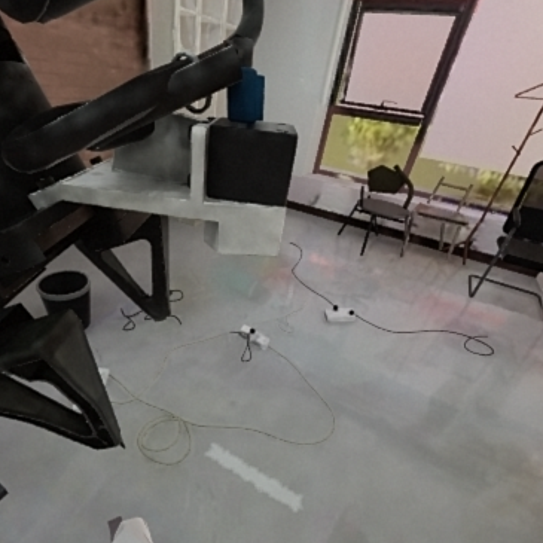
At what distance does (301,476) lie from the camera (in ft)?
3.913

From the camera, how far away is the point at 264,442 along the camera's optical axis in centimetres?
127.9

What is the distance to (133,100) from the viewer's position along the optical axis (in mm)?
94

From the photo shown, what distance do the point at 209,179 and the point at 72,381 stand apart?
0.270ft

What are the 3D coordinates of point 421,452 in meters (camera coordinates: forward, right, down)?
(1.409, 0.576, 0.782)

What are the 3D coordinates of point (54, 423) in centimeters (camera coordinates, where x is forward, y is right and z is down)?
(11.8, -9.3, 6.5)

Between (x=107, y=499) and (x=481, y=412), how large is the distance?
5.522 feet

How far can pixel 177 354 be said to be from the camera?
1593mm

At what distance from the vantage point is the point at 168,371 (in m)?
1.488

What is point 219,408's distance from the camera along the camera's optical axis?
137.1 centimetres

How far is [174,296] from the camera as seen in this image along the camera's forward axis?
6.637 feet

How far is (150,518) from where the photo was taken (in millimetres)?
947

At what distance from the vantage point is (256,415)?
1.382 m

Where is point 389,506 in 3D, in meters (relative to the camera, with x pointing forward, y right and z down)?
(1.177, 0.382, 0.862)
